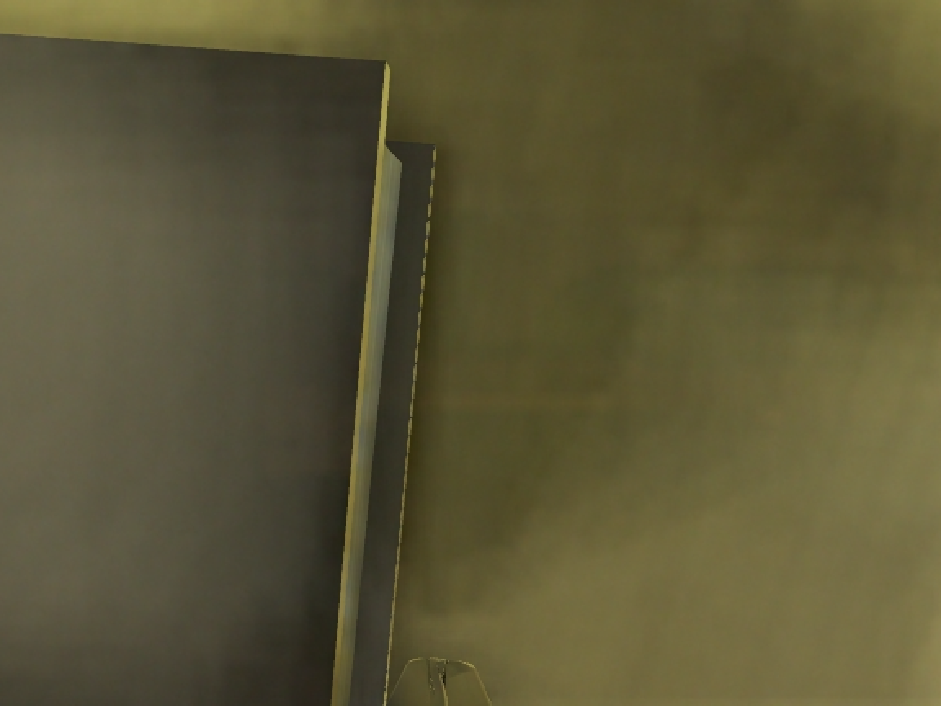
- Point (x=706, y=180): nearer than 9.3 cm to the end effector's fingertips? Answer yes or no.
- Yes
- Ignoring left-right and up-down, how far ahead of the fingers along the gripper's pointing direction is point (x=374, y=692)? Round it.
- 1 cm
